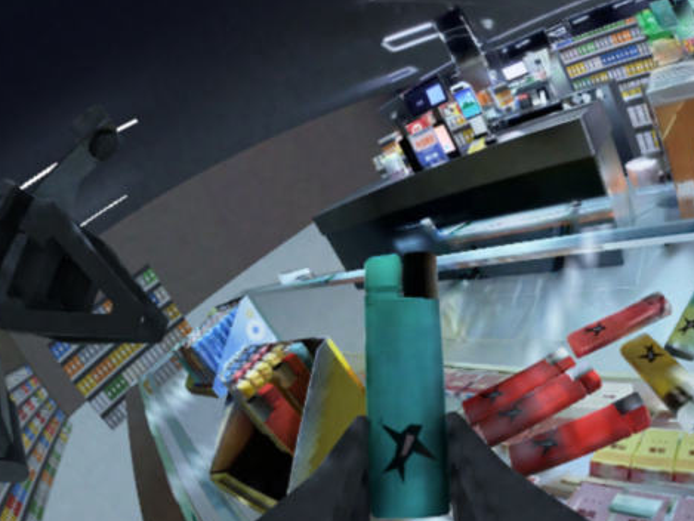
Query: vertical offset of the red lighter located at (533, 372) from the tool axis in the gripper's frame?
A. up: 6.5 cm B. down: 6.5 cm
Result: B. down: 6.5 cm
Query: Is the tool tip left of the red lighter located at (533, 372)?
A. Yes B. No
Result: A. Yes
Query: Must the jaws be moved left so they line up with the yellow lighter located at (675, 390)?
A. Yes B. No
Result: B. No
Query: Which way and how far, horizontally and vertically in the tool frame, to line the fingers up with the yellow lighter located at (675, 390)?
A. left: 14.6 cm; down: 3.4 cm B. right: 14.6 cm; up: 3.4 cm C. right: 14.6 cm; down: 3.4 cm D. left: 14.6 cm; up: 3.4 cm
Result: C. right: 14.6 cm; down: 3.4 cm
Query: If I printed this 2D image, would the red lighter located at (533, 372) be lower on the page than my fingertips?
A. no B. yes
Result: A. no
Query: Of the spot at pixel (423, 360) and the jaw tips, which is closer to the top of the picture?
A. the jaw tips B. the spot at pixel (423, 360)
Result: B. the spot at pixel (423, 360)
